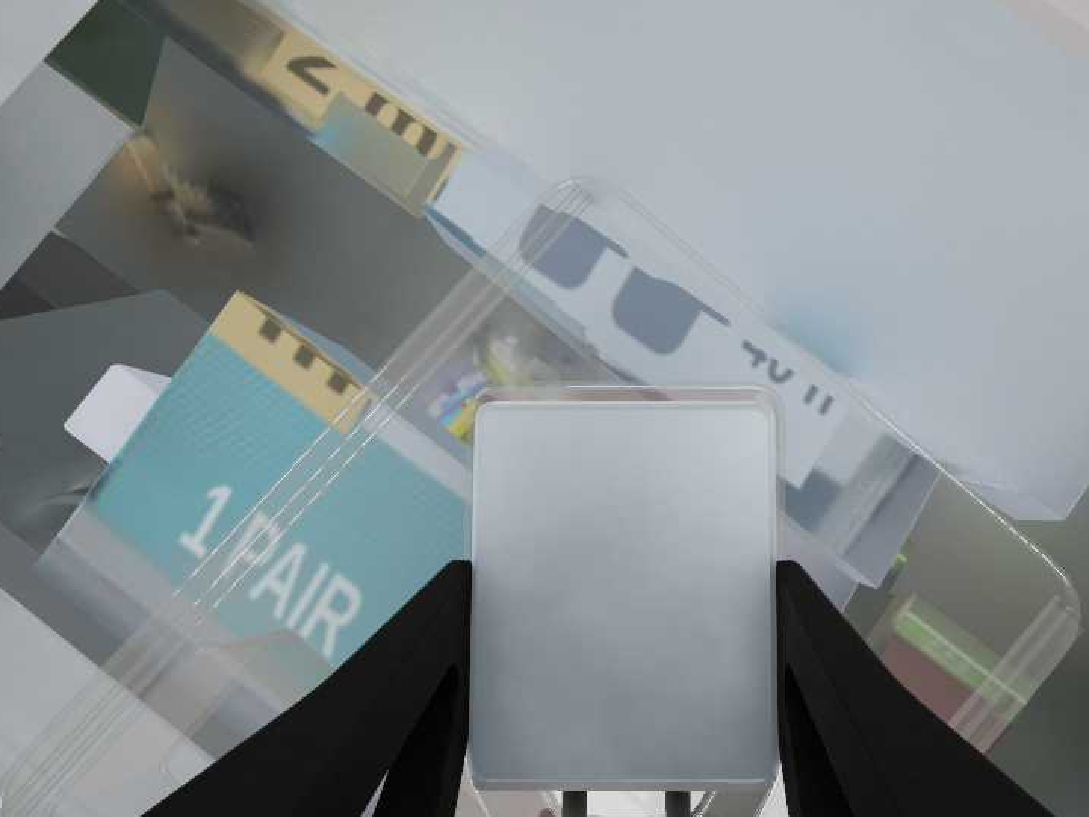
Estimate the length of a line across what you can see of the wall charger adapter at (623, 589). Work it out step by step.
Actual size ≈ 5.7 cm
Opposite edges: (623, 401), (623, 791)
Size in pixels = 791 - 401 = 390 px
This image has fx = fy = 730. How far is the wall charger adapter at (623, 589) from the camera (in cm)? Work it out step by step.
Distance from the camera = focal length · actual size / size in pixels = 730 · 5.7 / 390 = 10.7 cm
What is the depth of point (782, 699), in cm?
10.3
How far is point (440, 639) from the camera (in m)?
0.093
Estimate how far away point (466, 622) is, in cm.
10.6
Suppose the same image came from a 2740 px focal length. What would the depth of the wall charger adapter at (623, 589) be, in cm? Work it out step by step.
Distance from the camera = focal length · actual size / size in pixels = 2740 · 5.7 / 390 = 40.0 cm
